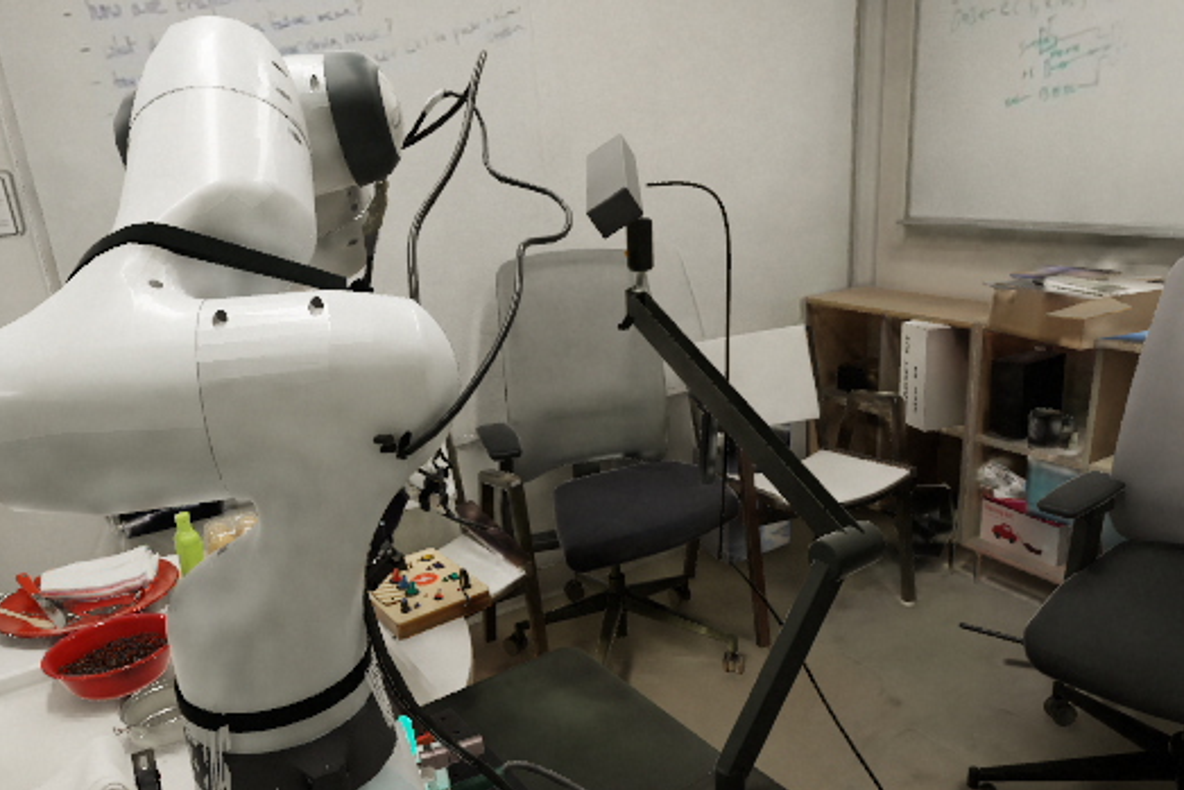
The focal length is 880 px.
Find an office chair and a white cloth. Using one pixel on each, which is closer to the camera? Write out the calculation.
Office chair: at (560, 367), depth ≈ 242.8 cm
White cloth: at (66, 580), depth ≈ 139.0 cm
Compare the depths: 139.0 < 242.8
Closer: white cloth
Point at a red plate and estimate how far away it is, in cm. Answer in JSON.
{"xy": [7, 625], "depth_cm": 130.2}
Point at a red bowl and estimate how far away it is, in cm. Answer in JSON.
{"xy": [121, 680], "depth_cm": 110.1}
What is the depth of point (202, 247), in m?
0.486
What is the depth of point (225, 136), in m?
0.518
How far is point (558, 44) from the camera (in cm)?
239.4
